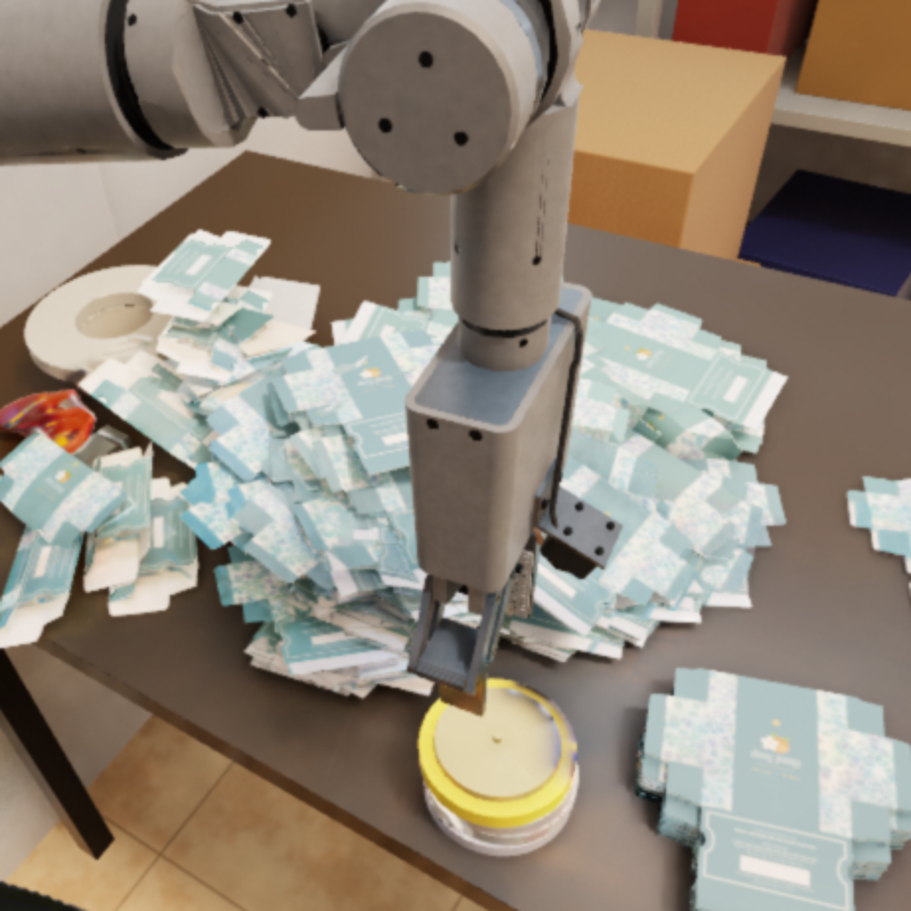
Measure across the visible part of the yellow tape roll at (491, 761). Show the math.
Real size ≈ 9.4 cm
Opposite edges: (419, 753), (577, 753)
Size in the image = 577 − 419 = 158 px
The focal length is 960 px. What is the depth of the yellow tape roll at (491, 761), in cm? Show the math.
Depth = focal length × real size / size in the image = 960 × 9.4 / 158 = 57.1 cm
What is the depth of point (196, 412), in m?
0.821
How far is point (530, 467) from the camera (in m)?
0.382
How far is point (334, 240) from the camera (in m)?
1.089
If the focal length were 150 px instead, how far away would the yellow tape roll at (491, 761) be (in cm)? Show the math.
Depth = focal length × real size / size in the image = 150 × 9.4 / 158 = 8.9 cm
